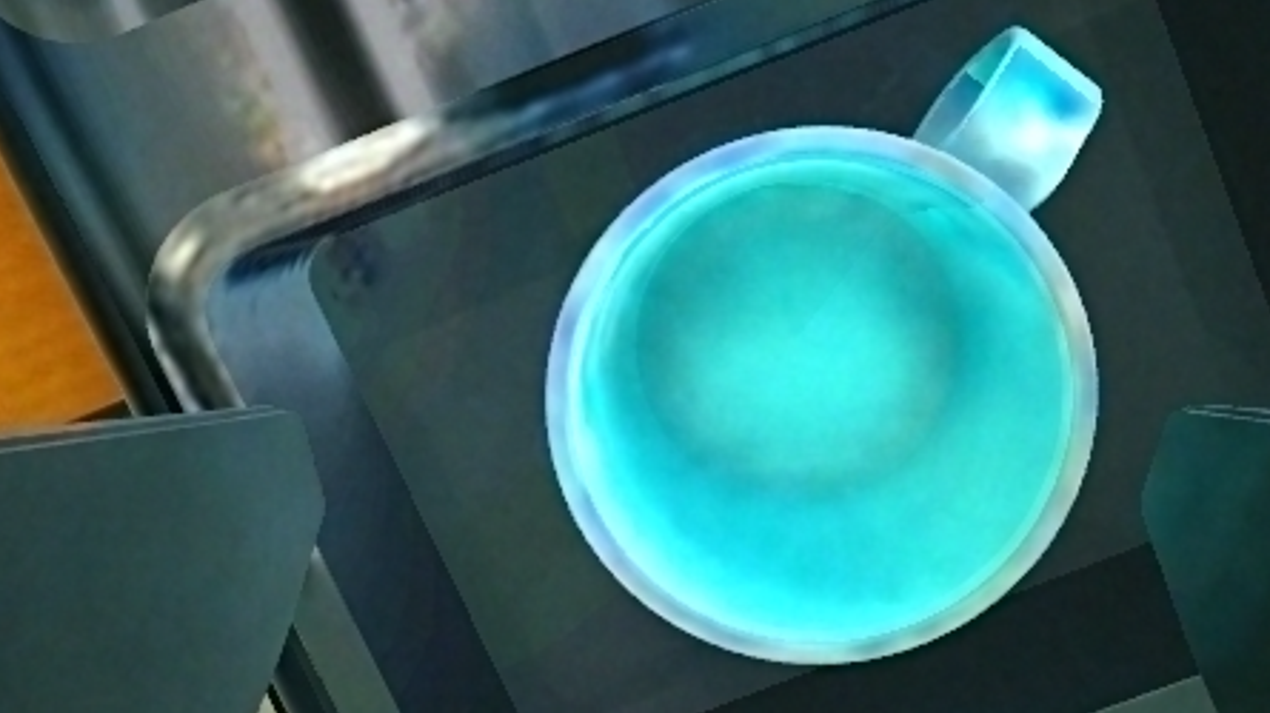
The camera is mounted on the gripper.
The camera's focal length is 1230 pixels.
(1) Determine the physical width of the turquoise cup @ [883, 486]. Reply in plain English.
Solution: Around 6.1 cm, I'd say.
